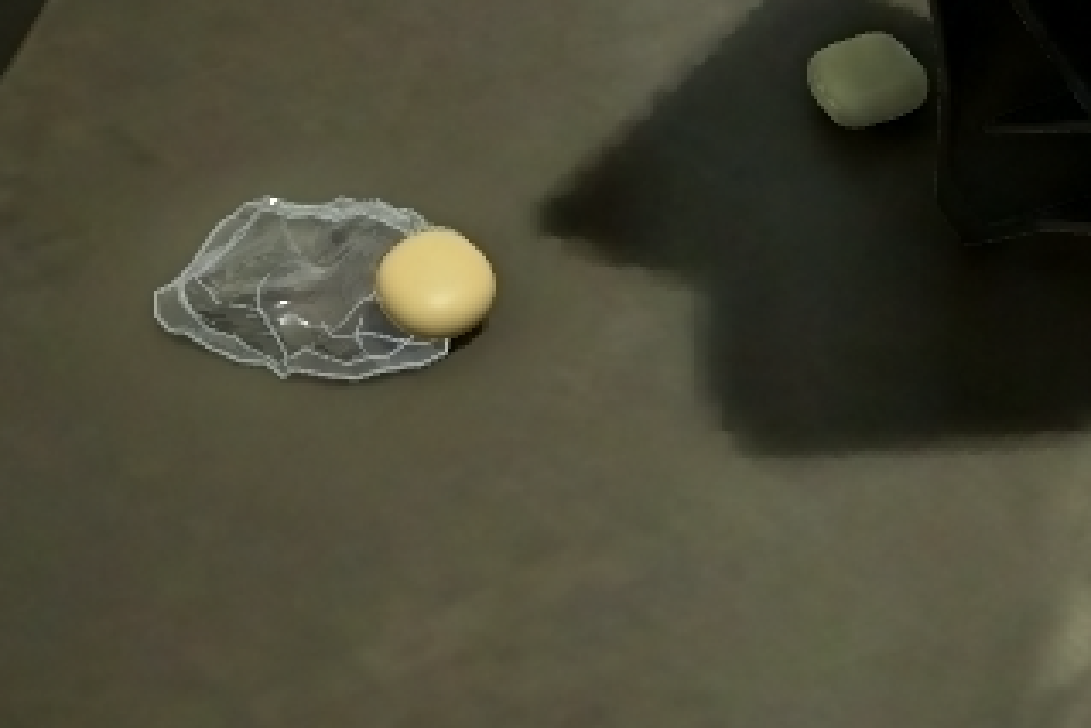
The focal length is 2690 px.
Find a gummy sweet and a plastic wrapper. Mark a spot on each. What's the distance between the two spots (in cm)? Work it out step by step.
Gummy sweet: at (422, 271), depth ~ 52.3 cm
Plastic wrapper: at (265, 268), depth ~ 52.9 cm
Difference across the image ~ 3.2 cm
Depth difference = 52.9 - 52.3 = 0.6 cm
Total distance = sqrt(difference across the image**2 + depth difference**2) = sqrt(3.2**2 + 0.6**2) = 3.3 cm
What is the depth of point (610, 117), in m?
0.581
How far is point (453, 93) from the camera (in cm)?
58.8
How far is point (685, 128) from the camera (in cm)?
57.9
